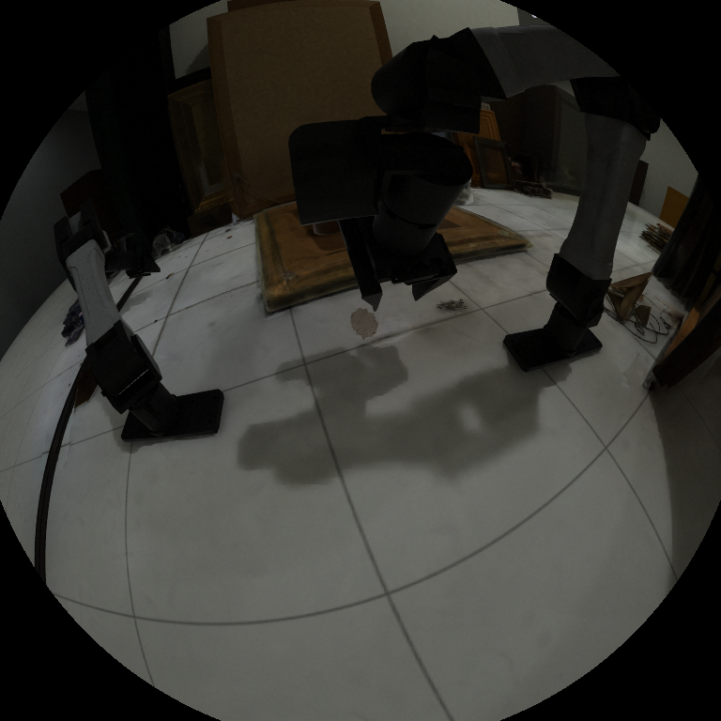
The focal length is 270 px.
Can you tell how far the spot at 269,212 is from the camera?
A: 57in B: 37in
B
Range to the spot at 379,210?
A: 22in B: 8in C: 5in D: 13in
B
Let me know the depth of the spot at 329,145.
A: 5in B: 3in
A
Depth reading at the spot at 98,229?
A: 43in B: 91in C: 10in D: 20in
C
